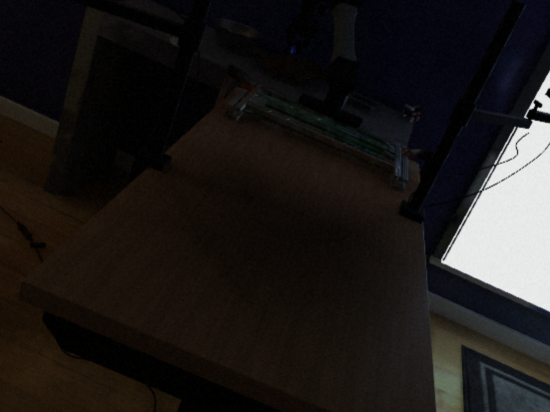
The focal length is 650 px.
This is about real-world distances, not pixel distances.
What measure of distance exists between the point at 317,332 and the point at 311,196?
50.1 cm

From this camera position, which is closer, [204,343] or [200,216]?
[204,343]

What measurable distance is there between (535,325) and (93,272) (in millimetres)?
2311

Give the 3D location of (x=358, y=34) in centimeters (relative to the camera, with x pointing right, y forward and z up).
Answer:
(32.5, 250.4, 66.6)

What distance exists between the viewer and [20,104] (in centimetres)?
298.2

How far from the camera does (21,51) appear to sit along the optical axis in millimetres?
2885

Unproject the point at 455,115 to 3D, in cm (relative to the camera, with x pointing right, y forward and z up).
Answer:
(40.6, 144.9, 20.4)

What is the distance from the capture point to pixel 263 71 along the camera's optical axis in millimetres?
2323

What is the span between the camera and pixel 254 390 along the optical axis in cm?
87.4

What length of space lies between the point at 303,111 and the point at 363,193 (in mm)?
396

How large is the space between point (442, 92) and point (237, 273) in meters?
1.691

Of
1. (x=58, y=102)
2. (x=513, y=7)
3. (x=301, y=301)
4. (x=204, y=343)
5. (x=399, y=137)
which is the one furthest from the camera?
(x=58, y=102)

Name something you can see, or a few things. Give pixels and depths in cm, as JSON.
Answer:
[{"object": "silver metal bowl", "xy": [239, 41], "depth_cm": 237.5}, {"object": "brown wooden tray", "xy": [287, 62], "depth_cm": 245.3}]

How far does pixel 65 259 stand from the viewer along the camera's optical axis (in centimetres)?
94.5

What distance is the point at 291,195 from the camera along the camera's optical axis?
1.427 meters

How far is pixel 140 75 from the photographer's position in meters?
2.788

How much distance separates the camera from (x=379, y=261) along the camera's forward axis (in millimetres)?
1298

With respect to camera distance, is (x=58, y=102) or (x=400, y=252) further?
(x=58, y=102)
